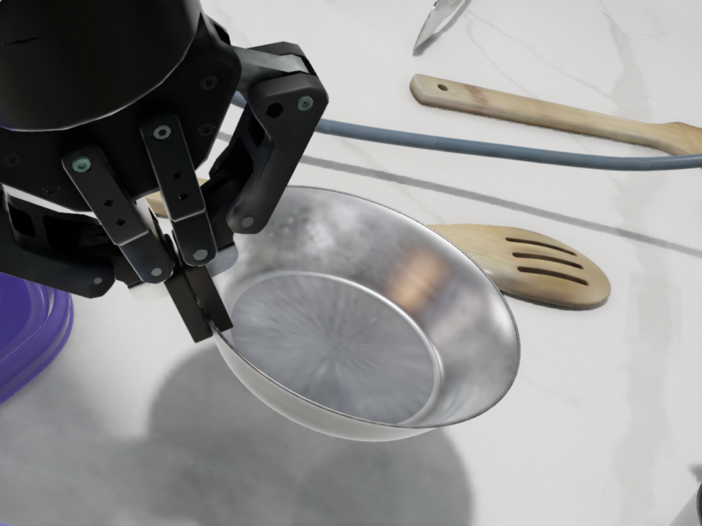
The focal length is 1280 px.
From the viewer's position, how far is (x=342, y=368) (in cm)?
48.7

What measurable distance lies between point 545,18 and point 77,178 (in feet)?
2.17

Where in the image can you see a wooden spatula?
[429, 87]

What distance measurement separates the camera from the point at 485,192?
0.73 metres

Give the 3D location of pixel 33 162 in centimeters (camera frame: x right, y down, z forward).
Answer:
(-9.3, -3.0, 37.2)

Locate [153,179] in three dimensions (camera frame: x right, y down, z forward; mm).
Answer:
(-61, -26, 392)

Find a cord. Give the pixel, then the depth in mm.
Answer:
(503, 152), 704 mm

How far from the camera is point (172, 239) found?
59.0 cm

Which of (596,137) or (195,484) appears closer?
(195,484)

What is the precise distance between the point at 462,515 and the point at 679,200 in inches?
14.54

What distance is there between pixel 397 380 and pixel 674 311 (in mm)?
270

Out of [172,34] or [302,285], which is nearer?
[172,34]

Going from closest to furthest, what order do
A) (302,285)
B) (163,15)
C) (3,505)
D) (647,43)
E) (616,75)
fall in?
(163,15)
(3,505)
(302,285)
(616,75)
(647,43)

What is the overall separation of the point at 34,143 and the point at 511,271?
34.4 cm

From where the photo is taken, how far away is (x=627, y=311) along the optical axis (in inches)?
27.19

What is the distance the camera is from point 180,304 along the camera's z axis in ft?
1.42

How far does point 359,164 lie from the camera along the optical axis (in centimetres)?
70.5

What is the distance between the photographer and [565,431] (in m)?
0.59

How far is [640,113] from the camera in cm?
90.2
